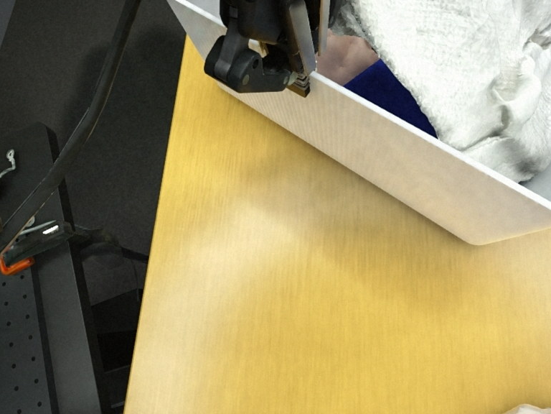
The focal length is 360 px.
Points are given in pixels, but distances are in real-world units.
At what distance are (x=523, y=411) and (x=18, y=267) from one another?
0.54 meters

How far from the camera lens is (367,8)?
25.1cm

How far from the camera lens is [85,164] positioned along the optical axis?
162.5 cm

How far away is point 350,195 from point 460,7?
19.3cm

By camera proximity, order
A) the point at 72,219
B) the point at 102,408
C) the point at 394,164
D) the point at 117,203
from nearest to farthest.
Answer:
1. the point at 394,164
2. the point at 102,408
3. the point at 72,219
4. the point at 117,203

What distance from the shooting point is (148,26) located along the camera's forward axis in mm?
1799

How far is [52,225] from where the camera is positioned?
434 millimetres

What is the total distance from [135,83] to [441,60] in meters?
1.71

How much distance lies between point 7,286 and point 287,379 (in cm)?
37.0

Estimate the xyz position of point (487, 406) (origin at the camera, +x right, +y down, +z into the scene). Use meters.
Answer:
(0.188, 0.177, 0.329)

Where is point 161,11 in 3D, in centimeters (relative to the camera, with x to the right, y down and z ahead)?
(-57.4, -98.1, 181.4)

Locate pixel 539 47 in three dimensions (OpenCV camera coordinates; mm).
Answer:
(247, -149, 349)

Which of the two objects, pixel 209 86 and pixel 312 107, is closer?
pixel 312 107

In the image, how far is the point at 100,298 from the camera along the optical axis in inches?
56.72

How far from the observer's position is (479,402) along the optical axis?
0.33m

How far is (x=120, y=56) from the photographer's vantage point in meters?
0.13

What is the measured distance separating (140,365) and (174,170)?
220 mm

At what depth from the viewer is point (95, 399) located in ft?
1.36

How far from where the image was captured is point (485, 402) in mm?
330

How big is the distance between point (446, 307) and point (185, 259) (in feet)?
0.89

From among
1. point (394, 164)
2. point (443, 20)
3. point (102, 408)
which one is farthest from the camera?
point (102, 408)

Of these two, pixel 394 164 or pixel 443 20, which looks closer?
pixel 443 20

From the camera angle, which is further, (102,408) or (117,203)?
(117,203)
